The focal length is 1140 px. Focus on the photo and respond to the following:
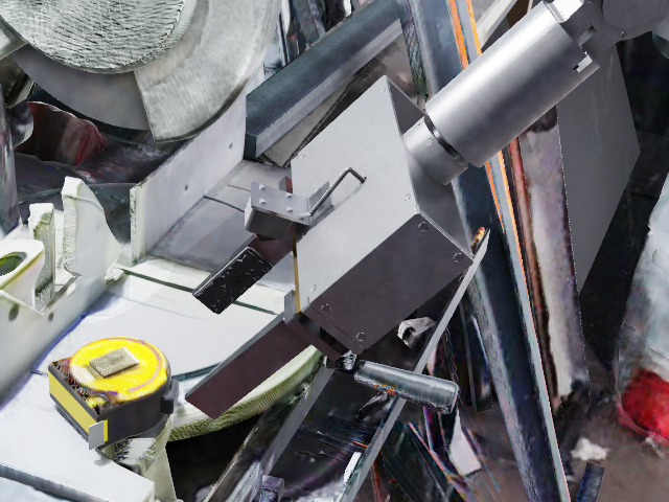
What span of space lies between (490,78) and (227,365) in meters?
0.213

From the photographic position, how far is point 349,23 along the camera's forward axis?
1.378 m

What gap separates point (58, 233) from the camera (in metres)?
0.936

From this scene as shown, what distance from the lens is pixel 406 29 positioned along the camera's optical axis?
49.78 inches

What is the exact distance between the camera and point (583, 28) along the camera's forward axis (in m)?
0.591

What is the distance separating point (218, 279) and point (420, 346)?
35.8 cm

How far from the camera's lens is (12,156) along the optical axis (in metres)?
0.928

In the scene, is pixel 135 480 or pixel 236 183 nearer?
pixel 135 480

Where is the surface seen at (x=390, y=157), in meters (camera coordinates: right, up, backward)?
(0.030, 0.051, -0.621)

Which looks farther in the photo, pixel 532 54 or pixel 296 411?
pixel 296 411

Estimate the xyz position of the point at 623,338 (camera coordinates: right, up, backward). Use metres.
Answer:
(0.567, -0.171, -2.239)

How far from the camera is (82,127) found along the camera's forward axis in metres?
1.195

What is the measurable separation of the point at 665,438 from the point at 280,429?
4.975ft

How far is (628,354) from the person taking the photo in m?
2.212

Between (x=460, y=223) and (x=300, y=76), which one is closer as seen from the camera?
(x=460, y=223)

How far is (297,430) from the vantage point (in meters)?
0.935

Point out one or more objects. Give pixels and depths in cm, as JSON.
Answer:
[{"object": "dark grey profile", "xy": [269, 121], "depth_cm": 113.3}]

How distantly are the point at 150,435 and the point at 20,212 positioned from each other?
1.014 ft
